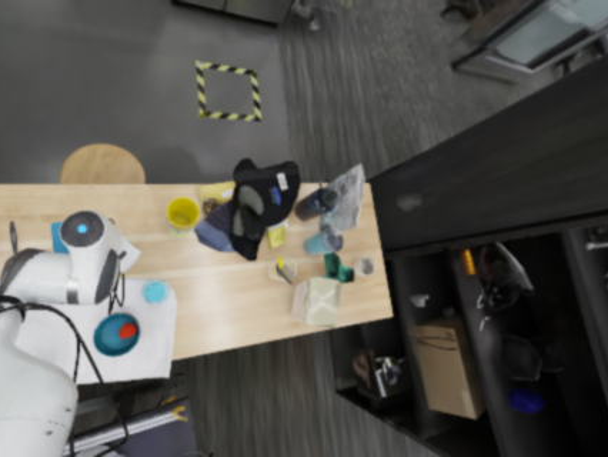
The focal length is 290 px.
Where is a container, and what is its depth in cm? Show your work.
Location: (297, 302)
Edge pixels: (296, 321), (302, 281)
Size in pixels = √((302 - 296)² + (321 - 281)²) = 40 px
Real size ≈ 14.0 cm
Depth = focal length · real size / size in pixels = 290 · 14.0 / 40 = 101.5 cm
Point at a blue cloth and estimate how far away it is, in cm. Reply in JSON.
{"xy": [219, 226], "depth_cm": 106.3}
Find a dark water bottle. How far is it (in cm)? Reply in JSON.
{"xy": [311, 204], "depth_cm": 105.3}
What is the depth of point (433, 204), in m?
1.30
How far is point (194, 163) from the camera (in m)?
2.15
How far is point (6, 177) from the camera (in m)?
1.75
